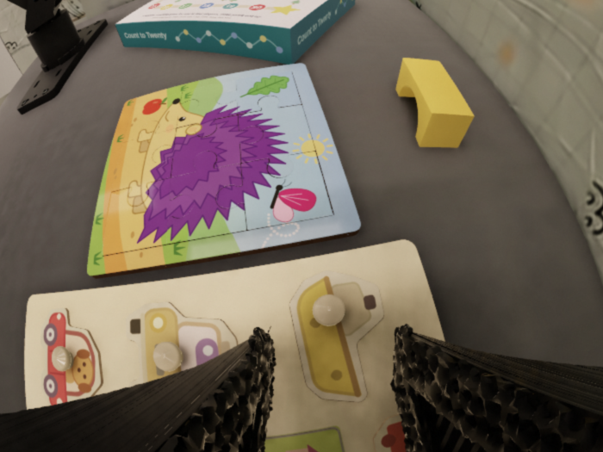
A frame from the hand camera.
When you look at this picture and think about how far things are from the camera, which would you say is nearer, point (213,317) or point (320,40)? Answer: Point (213,317).
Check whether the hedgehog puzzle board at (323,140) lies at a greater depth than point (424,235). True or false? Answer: True.
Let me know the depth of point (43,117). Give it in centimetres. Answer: 20.5 cm or so.
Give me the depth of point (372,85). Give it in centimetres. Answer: 19.2 cm from the camera.
